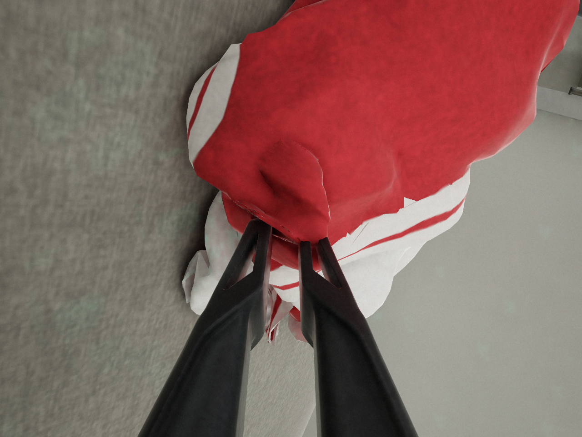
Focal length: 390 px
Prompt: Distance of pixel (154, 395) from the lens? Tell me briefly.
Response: Estimated at 16.8 cm.

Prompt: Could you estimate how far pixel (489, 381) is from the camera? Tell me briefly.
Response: Approximately 54.3 cm.

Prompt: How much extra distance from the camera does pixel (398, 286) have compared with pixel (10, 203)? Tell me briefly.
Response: 52.0 cm more distance.

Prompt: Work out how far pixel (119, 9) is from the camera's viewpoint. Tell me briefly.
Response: About 9.8 cm from the camera.

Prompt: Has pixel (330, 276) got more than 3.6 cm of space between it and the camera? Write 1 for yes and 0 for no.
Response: 1

